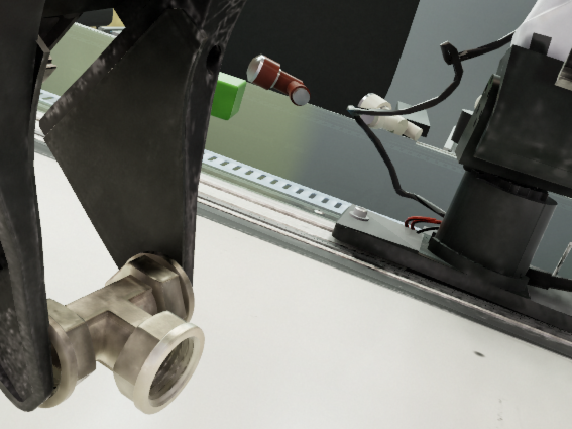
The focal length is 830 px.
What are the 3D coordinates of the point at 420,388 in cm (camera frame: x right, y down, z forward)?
(6.4, 8.2, 39.6)

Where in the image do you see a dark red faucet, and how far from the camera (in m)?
[271, 75], 1.065 m

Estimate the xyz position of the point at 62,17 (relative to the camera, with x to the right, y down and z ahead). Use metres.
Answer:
(-0.068, -0.060, 0.253)

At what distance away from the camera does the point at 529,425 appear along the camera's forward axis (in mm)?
394

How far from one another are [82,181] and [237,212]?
30.4 cm

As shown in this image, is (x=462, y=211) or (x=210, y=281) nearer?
(x=210, y=281)

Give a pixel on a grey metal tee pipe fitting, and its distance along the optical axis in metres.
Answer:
(83,334), 0.206 metres

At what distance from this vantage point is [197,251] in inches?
18.74

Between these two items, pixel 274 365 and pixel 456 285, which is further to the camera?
pixel 456 285

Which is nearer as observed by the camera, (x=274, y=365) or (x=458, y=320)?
(x=274, y=365)

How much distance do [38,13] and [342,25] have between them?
197.0 centimetres

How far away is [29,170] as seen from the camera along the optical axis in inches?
7.27

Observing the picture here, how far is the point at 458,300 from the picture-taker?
52.9 cm

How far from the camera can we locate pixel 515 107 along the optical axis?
0.49 m

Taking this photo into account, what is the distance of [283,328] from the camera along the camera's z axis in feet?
1.35

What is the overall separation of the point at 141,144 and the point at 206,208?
0.31 m

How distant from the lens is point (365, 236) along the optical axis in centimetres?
54.5

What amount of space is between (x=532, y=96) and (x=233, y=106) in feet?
1.28

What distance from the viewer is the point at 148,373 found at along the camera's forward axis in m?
0.21
